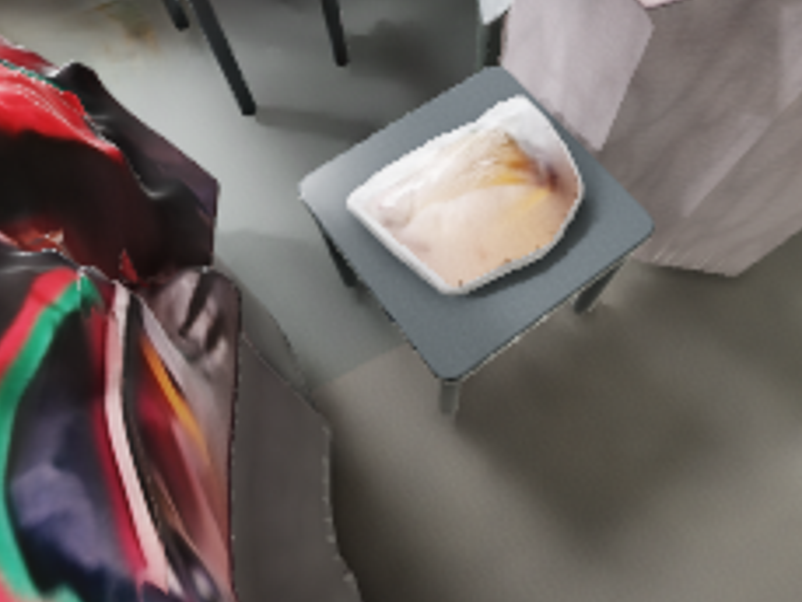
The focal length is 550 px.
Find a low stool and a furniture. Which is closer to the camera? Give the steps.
Low stool: at (614, 236), depth ≈ 60.0 cm
Furniture: at (218, 40), depth ≈ 82.1 cm
Comparison: 60.0 < 82.1
Answer: low stool
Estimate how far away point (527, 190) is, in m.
0.574
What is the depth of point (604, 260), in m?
0.589
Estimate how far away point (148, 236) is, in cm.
40.3
